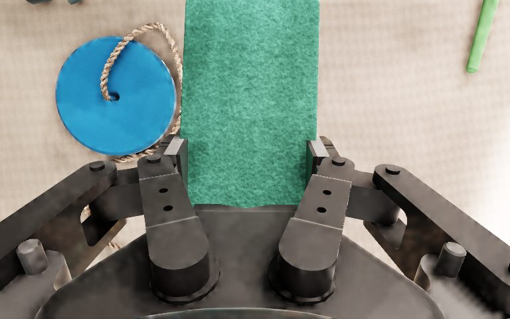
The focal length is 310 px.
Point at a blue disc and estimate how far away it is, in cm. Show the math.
Pixel: (99, 133)
Endpoints: (71, 52), (159, 140)
Size in pixels = √((159 − 71)² + (140 − 52)²) = 124 px
True size ≈ 10.6 cm
Distance = focal length × true size / size in pixels = 310 × 10.6 / 124 = 26.5 cm
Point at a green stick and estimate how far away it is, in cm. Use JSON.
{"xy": [481, 40], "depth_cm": 28.2}
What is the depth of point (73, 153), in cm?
29.0
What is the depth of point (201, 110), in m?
0.134
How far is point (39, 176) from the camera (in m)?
0.291
